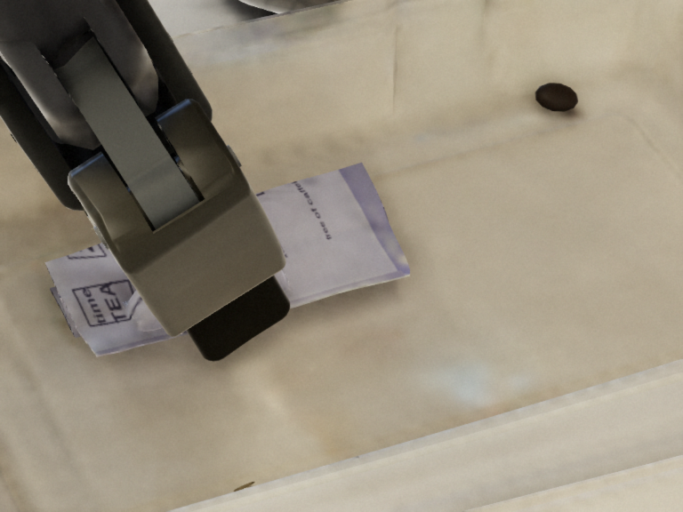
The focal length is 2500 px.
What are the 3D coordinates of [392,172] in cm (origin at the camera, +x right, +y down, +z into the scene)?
(1.2, -2.0, 59.1)

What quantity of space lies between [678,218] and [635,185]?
0.01m

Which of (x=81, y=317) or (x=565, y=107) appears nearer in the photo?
(x=81, y=317)

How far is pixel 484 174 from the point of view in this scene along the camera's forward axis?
1.946 ft

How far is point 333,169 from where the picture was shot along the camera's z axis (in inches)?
23.32

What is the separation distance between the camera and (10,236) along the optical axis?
22.31 inches

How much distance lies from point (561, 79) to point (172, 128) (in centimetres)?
20.2

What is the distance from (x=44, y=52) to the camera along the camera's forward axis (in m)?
0.43

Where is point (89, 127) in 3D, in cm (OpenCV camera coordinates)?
(-4.5, -2.3, 44.9)

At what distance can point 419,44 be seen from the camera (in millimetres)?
605

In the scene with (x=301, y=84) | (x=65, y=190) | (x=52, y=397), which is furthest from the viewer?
(x=301, y=84)

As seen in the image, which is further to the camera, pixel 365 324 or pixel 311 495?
pixel 365 324

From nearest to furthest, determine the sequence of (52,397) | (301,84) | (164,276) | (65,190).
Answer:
1. (164,276)
2. (65,190)
3. (52,397)
4. (301,84)

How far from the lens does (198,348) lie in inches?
20.85

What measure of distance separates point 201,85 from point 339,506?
0.468 feet

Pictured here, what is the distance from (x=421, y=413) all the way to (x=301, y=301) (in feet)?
0.12

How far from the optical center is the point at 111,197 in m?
0.43

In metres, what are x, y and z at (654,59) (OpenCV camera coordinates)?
(0.078, -0.049, 0.626)

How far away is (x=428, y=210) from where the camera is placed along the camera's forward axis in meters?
0.58

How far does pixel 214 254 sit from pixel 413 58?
0.17 metres

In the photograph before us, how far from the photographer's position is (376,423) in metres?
0.53

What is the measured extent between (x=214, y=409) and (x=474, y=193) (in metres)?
0.10

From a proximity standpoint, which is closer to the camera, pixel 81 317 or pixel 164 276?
pixel 164 276
